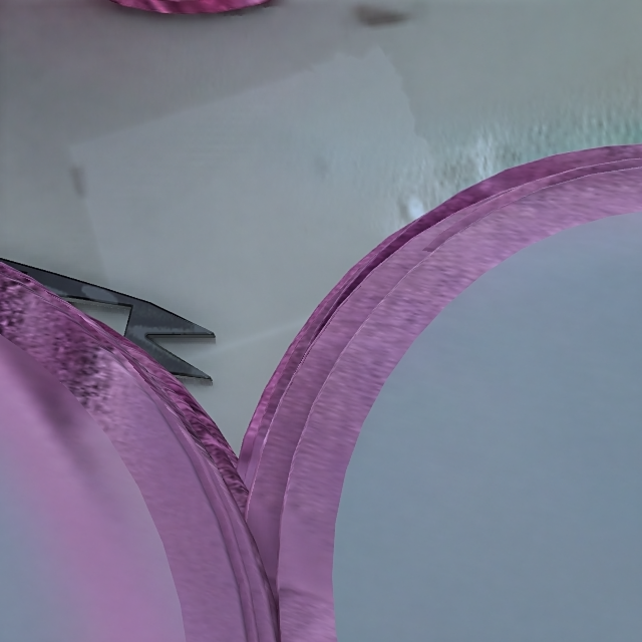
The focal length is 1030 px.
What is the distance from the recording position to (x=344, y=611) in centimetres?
18.3

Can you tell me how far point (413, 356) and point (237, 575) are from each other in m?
0.052

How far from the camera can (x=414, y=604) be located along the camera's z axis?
18.3 cm

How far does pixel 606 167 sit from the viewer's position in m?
0.212

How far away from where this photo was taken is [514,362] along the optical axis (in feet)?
0.640

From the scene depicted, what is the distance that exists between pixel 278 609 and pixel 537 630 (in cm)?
4.6

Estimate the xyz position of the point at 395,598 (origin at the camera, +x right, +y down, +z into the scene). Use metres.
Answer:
(0.013, 0.049, 0.183)

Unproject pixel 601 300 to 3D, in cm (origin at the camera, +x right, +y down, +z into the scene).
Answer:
(5.4, -0.4, 19.9)

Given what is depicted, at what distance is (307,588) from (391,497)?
2.2 cm

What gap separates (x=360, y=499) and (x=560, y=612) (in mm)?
40

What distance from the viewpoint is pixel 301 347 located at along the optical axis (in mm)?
215

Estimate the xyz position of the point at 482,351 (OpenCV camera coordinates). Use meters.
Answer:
(0.031, 0.006, 0.196)

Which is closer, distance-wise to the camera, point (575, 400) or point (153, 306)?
point (575, 400)

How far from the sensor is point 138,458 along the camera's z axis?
0.180 meters

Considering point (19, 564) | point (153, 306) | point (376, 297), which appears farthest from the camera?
point (153, 306)

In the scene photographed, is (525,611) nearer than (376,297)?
Yes

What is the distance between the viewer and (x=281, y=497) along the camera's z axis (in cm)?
19.6

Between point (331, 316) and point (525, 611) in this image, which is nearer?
point (525, 611)

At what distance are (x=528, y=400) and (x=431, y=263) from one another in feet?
0.106

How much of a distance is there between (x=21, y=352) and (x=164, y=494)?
3.8cm

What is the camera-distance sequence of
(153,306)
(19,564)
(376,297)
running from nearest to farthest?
(19,564)
(376,297)
(153,306)

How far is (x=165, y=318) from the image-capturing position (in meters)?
0.329

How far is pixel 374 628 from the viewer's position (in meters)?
0.182
